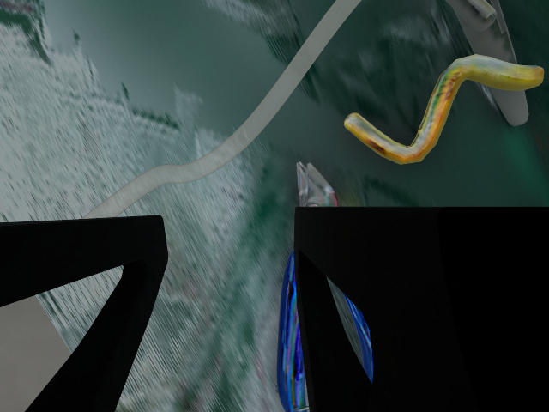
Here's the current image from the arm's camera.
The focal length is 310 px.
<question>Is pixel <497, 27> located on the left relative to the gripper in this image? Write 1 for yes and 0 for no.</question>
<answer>0</answer>
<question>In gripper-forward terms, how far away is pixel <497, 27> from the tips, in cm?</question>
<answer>The gripper's remaining advance to be level with pixel <497, 27> is 6 cm.</answer>
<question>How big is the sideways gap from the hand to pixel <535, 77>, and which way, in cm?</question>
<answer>The lateral move that lines the hand up with pixel <535, 77> is 11 cm right.</answer>
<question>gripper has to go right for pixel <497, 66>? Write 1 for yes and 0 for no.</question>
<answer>1</answer>
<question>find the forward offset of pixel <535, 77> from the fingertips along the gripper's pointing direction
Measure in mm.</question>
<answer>Counting only the direction the gripper points, pixel <535, 77> is ahead of the jaw tips by 43 mm.</answer>
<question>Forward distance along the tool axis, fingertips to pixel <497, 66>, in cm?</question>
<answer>Counting only the direction the gripper points, pixel <497, 66> is ahead of the jaw tips by 4 cm.</answer>
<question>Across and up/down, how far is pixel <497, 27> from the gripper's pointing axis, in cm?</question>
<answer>To line the gripper up with pixel <497, 27> in its own frame, it should move 10 cm right and 6 cm up.</answer>
